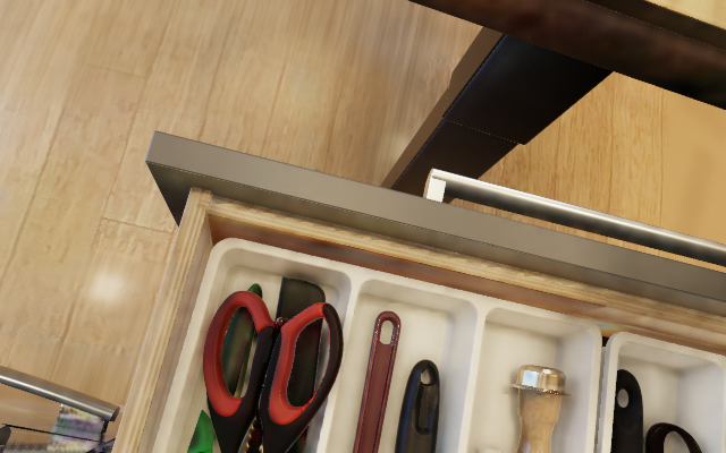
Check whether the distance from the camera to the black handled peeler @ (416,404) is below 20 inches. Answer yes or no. yes
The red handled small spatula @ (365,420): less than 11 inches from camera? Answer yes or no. no
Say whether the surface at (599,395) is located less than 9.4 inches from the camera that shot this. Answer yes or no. no
